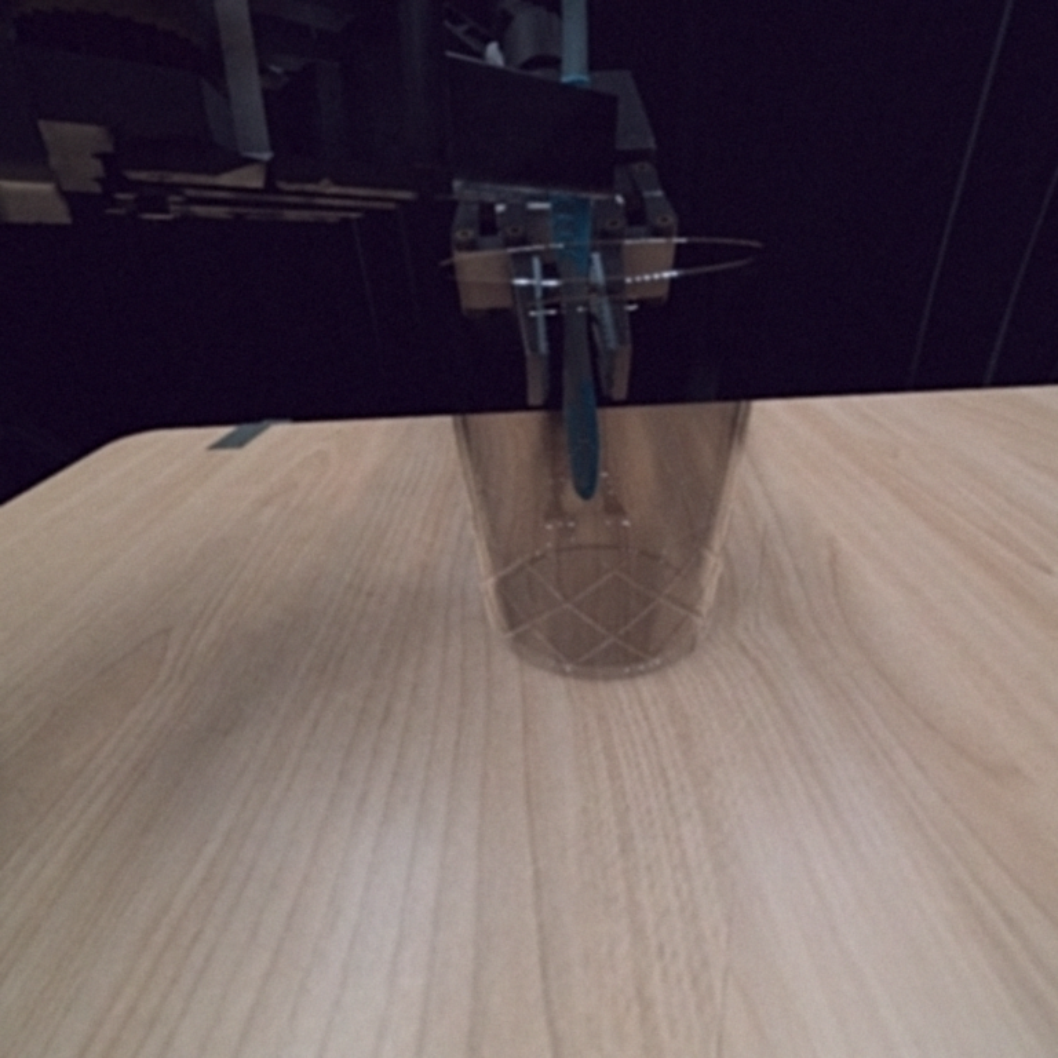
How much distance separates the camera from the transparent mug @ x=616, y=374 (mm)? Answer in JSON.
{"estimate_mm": 108}
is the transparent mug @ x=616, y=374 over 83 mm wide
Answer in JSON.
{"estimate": false}
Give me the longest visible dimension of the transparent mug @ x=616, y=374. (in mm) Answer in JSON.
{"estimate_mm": 123}
